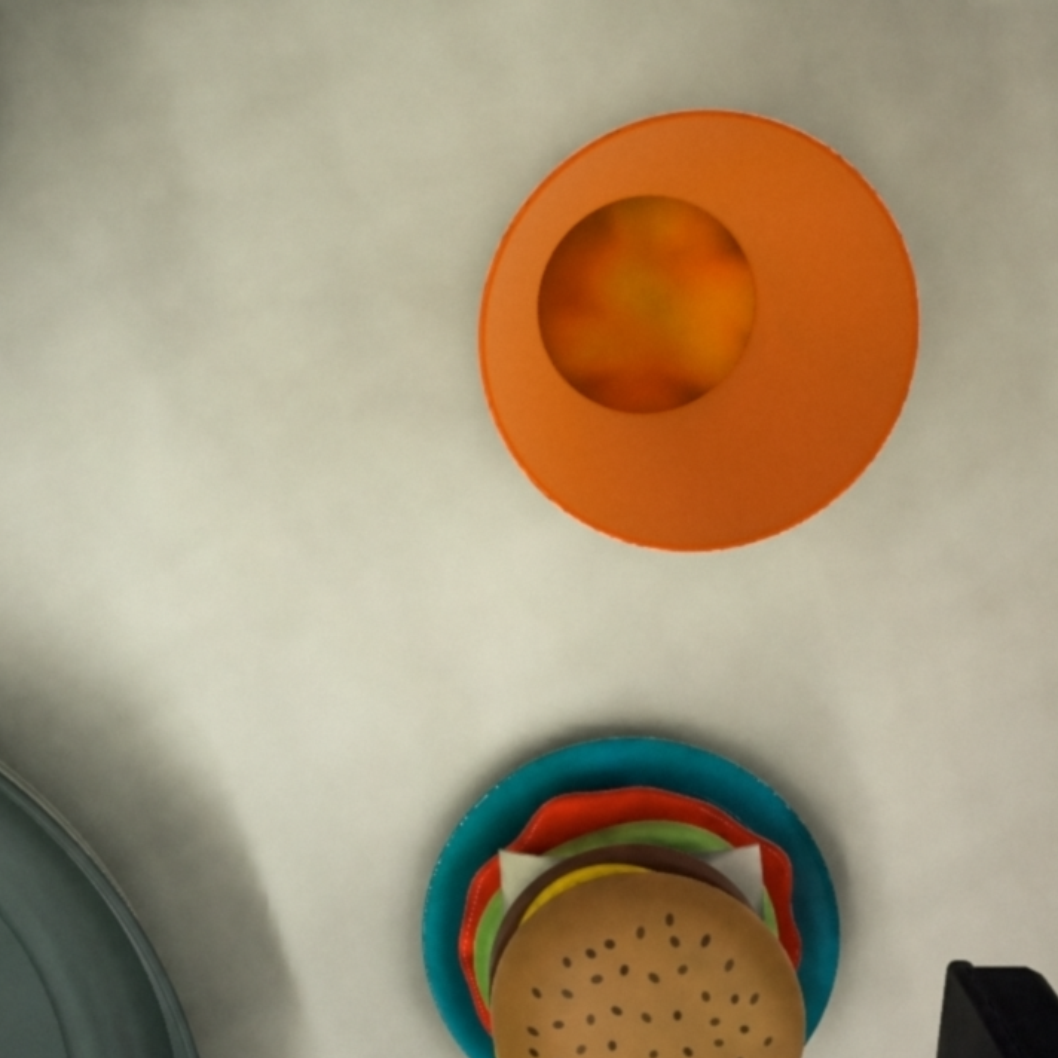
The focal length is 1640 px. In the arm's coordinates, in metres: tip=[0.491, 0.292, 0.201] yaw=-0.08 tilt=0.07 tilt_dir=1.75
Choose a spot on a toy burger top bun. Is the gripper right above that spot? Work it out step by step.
Toy burger top bun: pixel (650, 1030)
Where the gripper would land: (429, 496)
Gap right in the picture ≈ 0.046 m
Gap up in the picture ≈ -0.098 m
Picture right, in the arm's axes = (cos(yaw), sin(yaw)) = (cos(-0.08), sin(-0.08)) = (0.997, -0.080)
Picture up, in the arm's axes = (-sin(yaw), cos(yaw)) = (0.080, 0.997)
Move = gap right × picture right + gap up × picture up = 0.046 × (0.997, -0.080) + (-0.098) × (0.080, 0.997) = (0.038, -0.101) m
New position = tip + move = (0.491, 0.292) + (0.038, -0.101) = (0.529, 0.191) m
Distance to move = √(0.038² + (-0.101)²) = 0.108 m
Lined up (within 0.02 m)? 0.108 ≥ 0.02, so no
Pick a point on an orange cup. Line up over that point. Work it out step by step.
Orange cup: pixel (627, 360)
Where the gripper would land: (429, 496)
Gap right in the picture ≈ 0.045 m
Gap up in the picture ≈ 0.032 m
Picture right, in the arm's axes = (cos(yaw), sin(yaw)) = (cos(-0.08), sin(-0.08)) = (0.997, -0.080)
Picture up, in the arm's axes = (-sin(yaw), cos(yaw)) = (0.080, 0.997)
Move = gap right × picture right + gap up × picture up = 0.045 × (0.997, -0.080) + 0.032 × (0.080, 0.997) = (0.047, 0.028) m
New position = tip + move = (0.491, 0.292) + (0.047, 0.028) = (0.538, 0.320) m
Distance to move = √(0.047² + 0.028²) = 0.055 m
Already lined up (within 0.02 m)? 0.055 ≥ 0.02, so no
